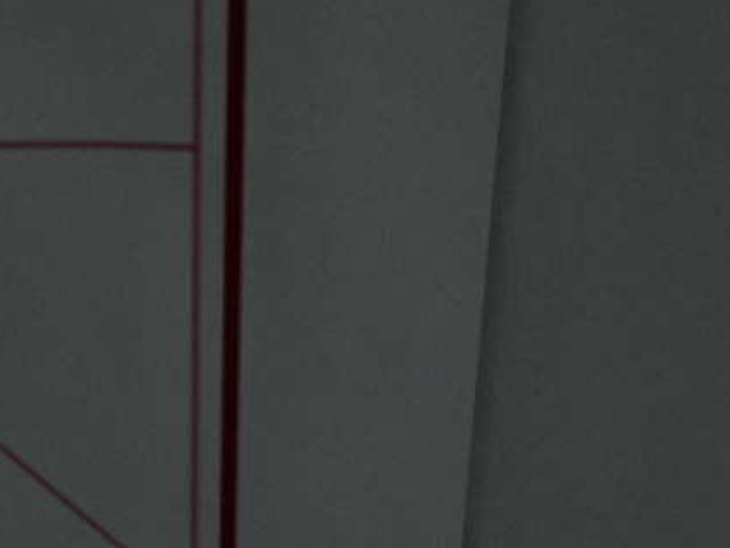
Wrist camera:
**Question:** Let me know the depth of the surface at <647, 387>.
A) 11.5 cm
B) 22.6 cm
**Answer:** A

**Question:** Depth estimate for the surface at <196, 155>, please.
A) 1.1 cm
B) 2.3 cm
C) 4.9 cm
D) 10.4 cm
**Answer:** D

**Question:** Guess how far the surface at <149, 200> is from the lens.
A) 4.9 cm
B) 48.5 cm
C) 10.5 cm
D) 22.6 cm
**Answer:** C

